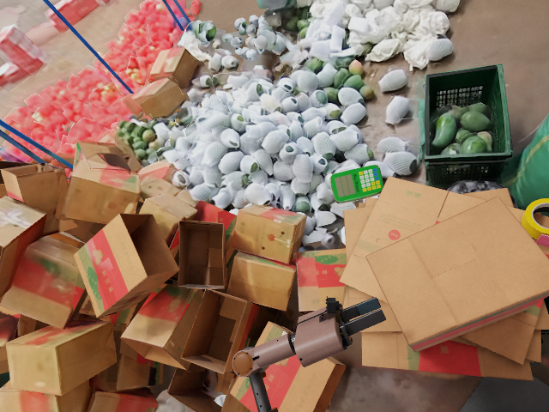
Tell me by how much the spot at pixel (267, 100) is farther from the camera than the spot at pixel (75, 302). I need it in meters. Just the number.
0.70
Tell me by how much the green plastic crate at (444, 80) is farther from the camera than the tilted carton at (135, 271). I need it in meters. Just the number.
0.52
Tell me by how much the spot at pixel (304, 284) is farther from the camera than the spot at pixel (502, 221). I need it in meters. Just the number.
0.95
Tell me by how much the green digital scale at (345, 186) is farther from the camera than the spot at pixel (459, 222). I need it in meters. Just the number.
0.95
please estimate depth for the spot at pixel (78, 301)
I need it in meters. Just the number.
1.58
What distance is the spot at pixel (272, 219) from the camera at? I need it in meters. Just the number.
1.66
